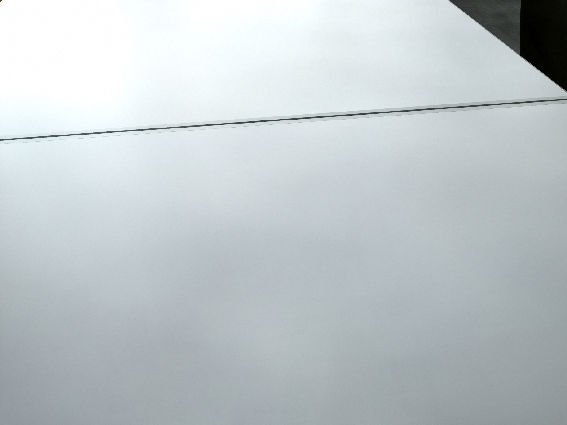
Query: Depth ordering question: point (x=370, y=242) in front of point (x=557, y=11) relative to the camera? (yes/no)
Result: Yes
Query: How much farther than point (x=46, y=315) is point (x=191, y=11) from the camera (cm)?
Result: Around 54.0 cm deeper.
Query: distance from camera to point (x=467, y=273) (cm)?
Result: Around 38.2 cm.
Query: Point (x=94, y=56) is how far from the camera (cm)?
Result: The depth is 74.4 cm.
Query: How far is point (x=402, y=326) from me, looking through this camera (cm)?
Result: I'd estimate 34.4 cm.
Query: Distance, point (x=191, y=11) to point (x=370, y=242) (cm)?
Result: approx 63.6 cm
